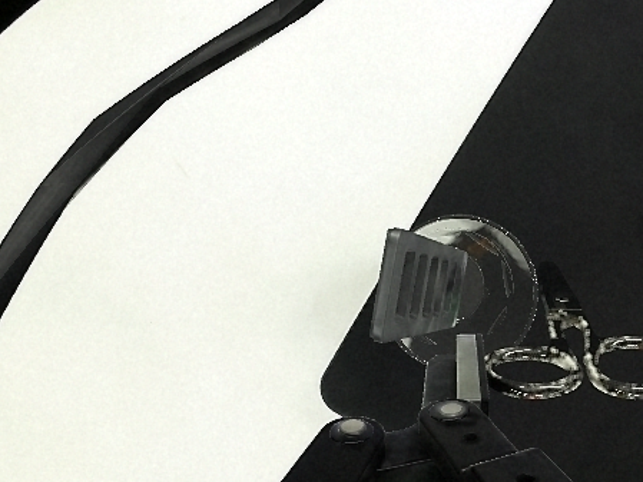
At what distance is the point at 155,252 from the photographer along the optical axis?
44.8 centimetres

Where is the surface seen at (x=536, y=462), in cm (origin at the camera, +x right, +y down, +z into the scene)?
(3.1, 3.3, 8.5)

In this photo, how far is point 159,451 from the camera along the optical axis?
443mm

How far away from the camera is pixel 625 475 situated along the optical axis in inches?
15.53

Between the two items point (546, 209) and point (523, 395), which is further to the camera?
point (546, 209)

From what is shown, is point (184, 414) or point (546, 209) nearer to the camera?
point (546, 209)

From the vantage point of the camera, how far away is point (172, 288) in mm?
446

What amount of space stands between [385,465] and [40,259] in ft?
1.393

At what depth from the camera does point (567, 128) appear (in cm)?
41.0

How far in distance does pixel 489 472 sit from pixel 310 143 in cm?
36.7

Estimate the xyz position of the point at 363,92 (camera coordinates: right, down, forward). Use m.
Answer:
(0.027, -0.104, 0.433)

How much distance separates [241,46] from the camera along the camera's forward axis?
0.266 feet

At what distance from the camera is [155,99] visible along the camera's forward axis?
7.8 centimetres

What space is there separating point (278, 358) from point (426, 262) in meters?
0.168

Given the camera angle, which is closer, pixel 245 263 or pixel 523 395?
pixel 523 395

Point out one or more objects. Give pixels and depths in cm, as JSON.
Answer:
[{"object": "metal scissors", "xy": [552, 279], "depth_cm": 22.8}]

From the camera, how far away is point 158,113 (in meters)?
0.453

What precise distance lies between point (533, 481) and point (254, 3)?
1.407 ft
